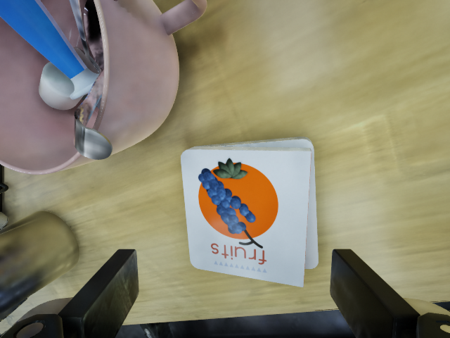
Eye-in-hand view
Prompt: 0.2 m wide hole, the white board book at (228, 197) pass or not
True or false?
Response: True

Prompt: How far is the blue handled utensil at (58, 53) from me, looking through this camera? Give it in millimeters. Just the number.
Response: 139

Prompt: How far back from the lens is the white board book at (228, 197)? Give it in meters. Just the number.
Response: 0.17

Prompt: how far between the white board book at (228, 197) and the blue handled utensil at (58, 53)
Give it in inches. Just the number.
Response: 5

